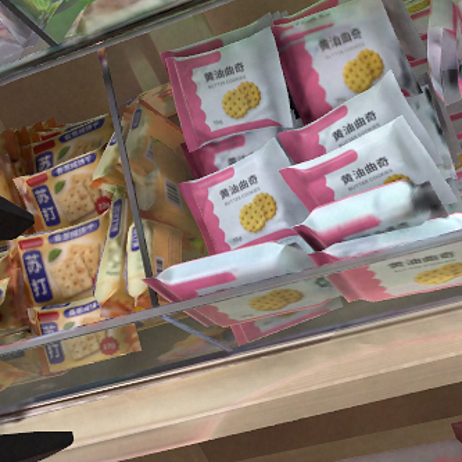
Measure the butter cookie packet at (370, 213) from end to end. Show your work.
Actual size: about 7.2 cm
Edge pixels: (299, 234), (436, 195)
Size in the image = sqrt((436 - 299)^2 + (234 - 195)^2) = 142 px
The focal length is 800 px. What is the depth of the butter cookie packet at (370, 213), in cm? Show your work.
Distance from the camera = focal length * actual size / size in the image = 800 * 7.2 / 142 = 40.6 cm
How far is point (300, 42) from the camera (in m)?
0.446
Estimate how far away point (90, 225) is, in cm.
47.9
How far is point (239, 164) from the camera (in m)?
0.446
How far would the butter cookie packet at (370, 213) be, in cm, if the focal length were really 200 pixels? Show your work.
Distance from the camera = focal length * actual size / size in the image = 200 * 7.2 / 142 = 10.1 cm
